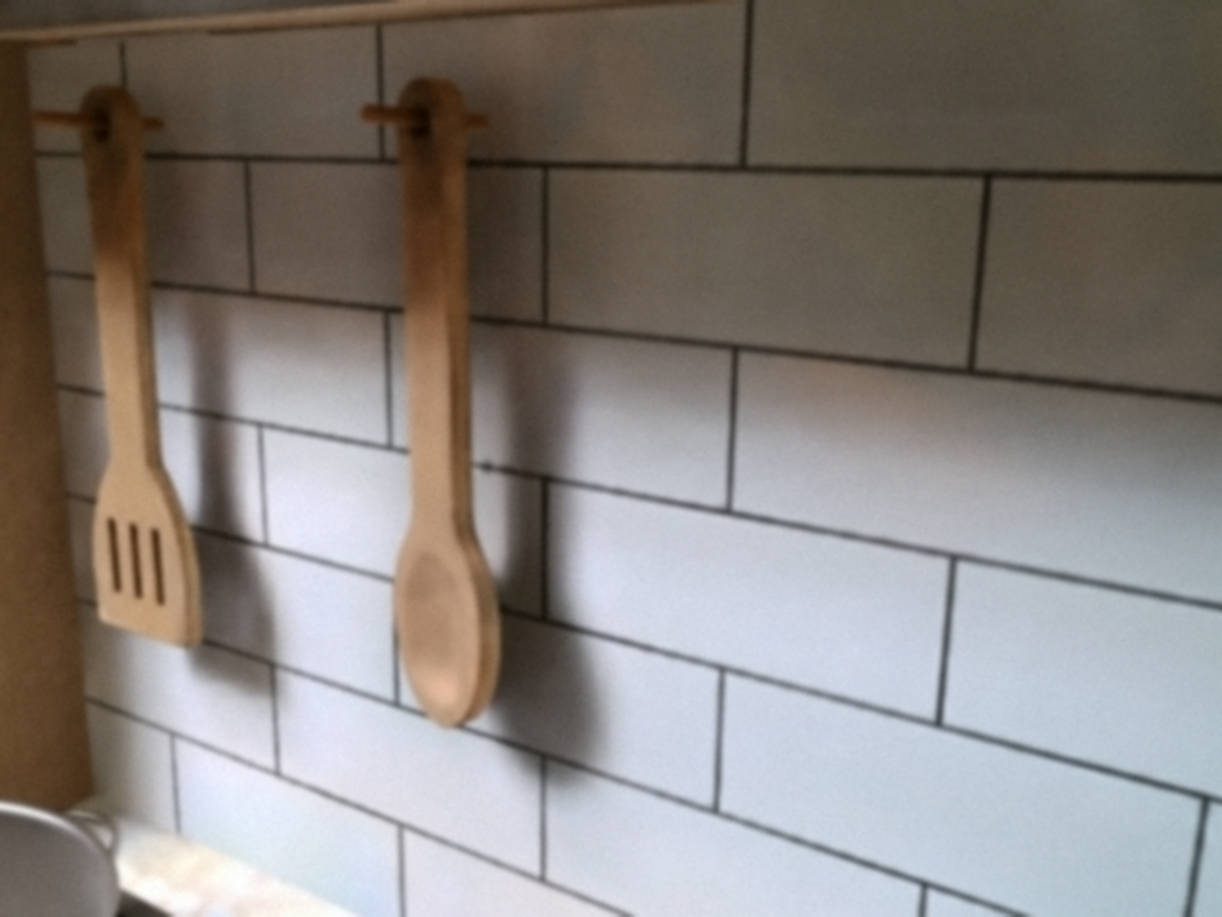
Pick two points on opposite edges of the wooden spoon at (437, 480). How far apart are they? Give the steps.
Actual size ≈ 15.2 cm
Endpoints: (412, 80), (453, 727)
Apparent size = sqrt((453 - 412)^2 + (727 - 80)^2) = 648 px
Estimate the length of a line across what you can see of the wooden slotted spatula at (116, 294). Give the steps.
Actual size ≈ 15.7 cm
Endpoints: (95, 86), (153, 637)
Apparent size = sqrt((153 - 95)^2 + (637 - 86)^2) = 554 px
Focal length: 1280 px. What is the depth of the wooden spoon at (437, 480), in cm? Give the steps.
Depth = focal length * actual size / apparent size = 1280 * 15.2 / 648 = 30.0 cm
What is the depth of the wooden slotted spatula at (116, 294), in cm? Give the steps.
Depth = focal length * actual size / apparent size = 1280 * 15.7 / 554 = 36.3 cm
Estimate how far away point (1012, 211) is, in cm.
23.6
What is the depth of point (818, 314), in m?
0.26
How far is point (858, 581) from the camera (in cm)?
27.0
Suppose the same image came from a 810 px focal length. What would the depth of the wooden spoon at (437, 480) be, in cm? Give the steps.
Depth = focal length * actual size / apparent size = 810 * 15.2 / 648 = 19.0 cm
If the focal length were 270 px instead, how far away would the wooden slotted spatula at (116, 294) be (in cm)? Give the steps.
Depth = focal length * actual size / apparent size = 270 * 15.7 / 554 = 7.7 cm
